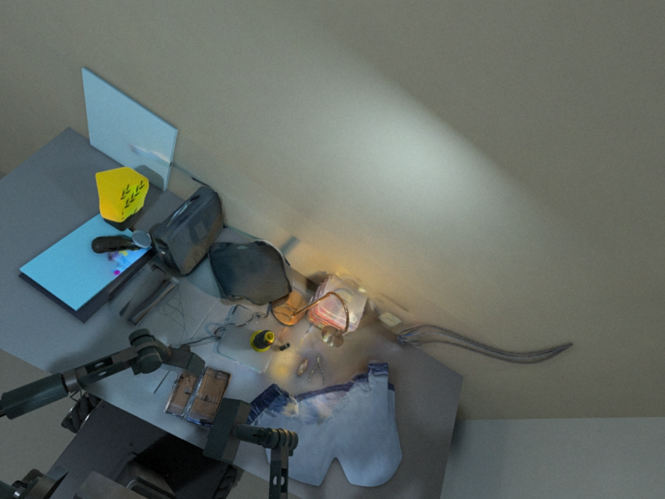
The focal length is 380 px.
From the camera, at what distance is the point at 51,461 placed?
1.509m

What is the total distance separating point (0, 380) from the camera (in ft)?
5.025

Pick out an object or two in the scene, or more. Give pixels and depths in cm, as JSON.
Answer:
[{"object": "black case", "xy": [193, 238], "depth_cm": 123.2}, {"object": "yellow container", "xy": [115, 194], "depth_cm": 110.6}, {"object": "cables", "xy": [556, 353], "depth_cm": 122.6}, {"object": "copper desk lamp", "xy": [291, 299], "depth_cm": 141.0}, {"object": "pale board", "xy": [130, 136], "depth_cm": 117.9}]

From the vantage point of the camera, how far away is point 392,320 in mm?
1477

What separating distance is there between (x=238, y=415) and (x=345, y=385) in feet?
1.465

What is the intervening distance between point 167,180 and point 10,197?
435 mm

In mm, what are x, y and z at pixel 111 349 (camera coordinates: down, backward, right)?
(289, -1107, -640)

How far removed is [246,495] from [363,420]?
844mm

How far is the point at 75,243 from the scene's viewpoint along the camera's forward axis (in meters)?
1.140

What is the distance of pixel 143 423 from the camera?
1.463 meters

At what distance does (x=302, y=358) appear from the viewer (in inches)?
53.33

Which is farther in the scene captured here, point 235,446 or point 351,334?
point 351,334

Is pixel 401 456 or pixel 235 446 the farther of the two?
pixel 401 456

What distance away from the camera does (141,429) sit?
57.24 inches

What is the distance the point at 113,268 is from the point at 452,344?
46.65 inches

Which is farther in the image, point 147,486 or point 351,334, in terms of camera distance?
point 351,334

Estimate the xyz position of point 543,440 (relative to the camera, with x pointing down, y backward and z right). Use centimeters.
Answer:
(80.5, -161.0, 89.0)

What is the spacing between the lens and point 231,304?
1.313 metres
